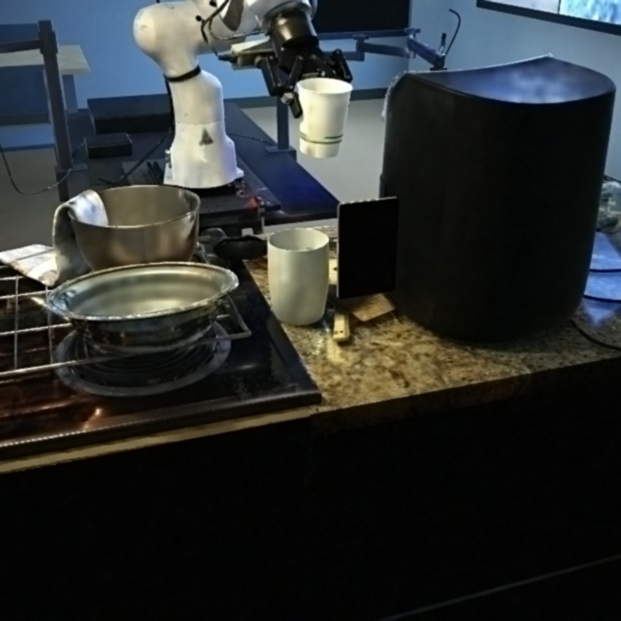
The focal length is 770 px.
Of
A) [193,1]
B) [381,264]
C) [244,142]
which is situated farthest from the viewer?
[244,142]

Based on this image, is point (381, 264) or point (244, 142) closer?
point (381, 264)

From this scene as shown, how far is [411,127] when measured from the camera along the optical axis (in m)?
1.035

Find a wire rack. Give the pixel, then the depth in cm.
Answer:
(39, 370), 95.0 cm

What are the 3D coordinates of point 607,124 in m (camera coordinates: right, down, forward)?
(0.391, -0.245, 1.012)

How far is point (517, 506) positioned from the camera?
3.757 ft

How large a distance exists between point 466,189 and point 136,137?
60.82 inches

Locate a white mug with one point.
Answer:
[309, 255]

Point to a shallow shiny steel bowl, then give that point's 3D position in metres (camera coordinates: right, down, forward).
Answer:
(167,299), at (-0.202, -0.016, 1.088)

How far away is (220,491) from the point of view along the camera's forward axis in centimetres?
99.9

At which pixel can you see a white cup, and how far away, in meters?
(324, 120), 1.201 meters

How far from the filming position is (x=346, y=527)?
3.461 feet

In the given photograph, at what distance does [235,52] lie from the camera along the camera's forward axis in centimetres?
128.8

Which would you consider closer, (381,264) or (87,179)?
(381,264)

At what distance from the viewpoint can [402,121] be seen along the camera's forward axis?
1051 millimetres

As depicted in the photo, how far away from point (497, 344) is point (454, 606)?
16.68 inches

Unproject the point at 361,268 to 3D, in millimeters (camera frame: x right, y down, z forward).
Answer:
(58, -48, 869)

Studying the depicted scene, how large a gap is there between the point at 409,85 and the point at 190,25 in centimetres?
73.9

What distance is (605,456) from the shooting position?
1.158 m

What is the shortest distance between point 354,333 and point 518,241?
26.9 centimetres

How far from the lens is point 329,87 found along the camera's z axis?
1253 millimetres
